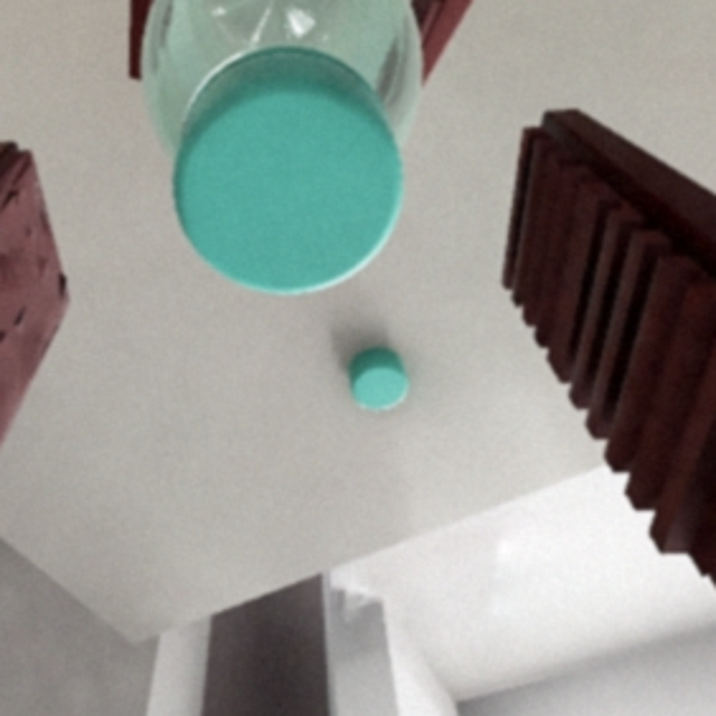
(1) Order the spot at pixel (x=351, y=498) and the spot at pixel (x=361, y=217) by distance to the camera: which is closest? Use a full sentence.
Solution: Of the two, the spot at pixel (x=351, y=498) and the spot at pixel (x=361, y=217), the one nearest the camera is the spot at pixel (x=361, y=217).
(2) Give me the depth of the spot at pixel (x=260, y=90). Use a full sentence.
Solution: The camera depth at the spot at pixel (x=260, y=90) is 0.078 m.
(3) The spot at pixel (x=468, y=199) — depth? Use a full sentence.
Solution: Measured from the camera, the spot at pixel (x=468, y=199) is 0.331 m away.
